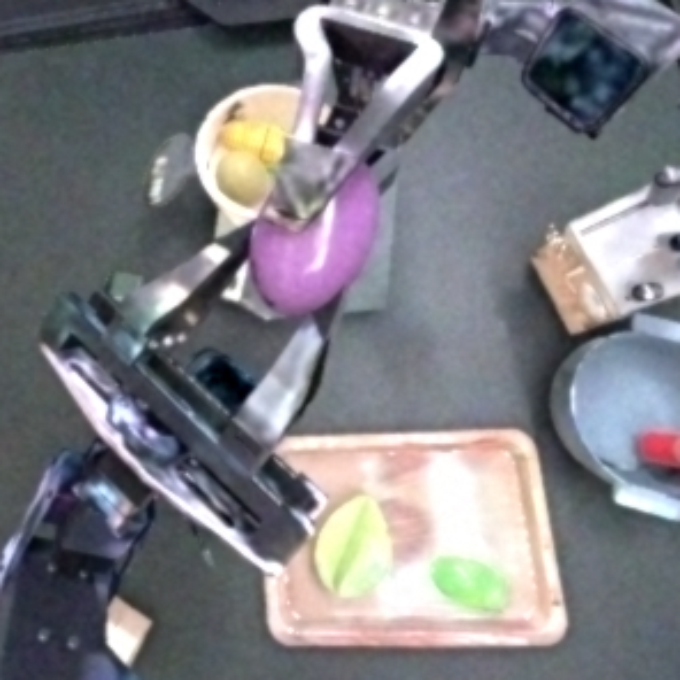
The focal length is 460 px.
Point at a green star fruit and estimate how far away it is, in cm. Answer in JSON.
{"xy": [366, 554], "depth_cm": 33.7}
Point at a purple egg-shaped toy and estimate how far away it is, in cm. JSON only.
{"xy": [320, 260], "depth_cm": 16.9}
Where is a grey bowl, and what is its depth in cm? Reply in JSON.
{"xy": [674, 393], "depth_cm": 37.6}
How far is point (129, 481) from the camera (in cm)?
20.3
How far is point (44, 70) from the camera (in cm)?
52.9
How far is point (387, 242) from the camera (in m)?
0.41
